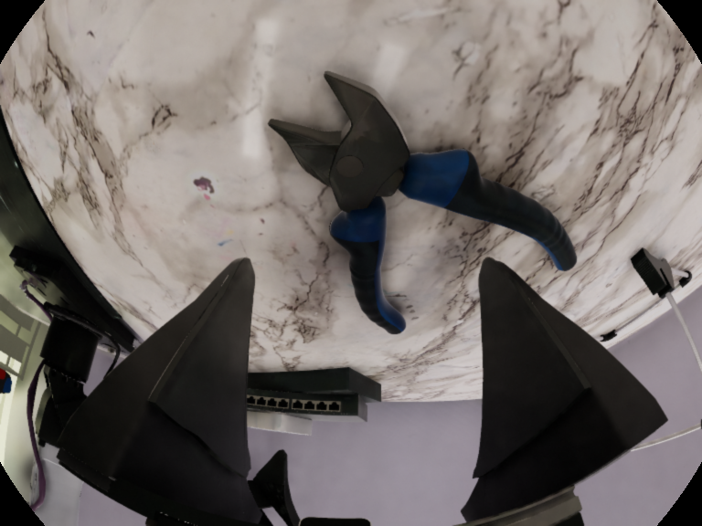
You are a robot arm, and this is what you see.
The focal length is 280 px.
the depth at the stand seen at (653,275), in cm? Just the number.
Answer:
10.8
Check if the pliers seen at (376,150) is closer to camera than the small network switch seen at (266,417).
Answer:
Yes.
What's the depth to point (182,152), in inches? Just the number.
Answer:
3.4
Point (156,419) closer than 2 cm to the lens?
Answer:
No.
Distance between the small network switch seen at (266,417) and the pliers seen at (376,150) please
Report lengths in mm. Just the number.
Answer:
314
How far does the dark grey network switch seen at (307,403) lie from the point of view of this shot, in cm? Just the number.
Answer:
28.5
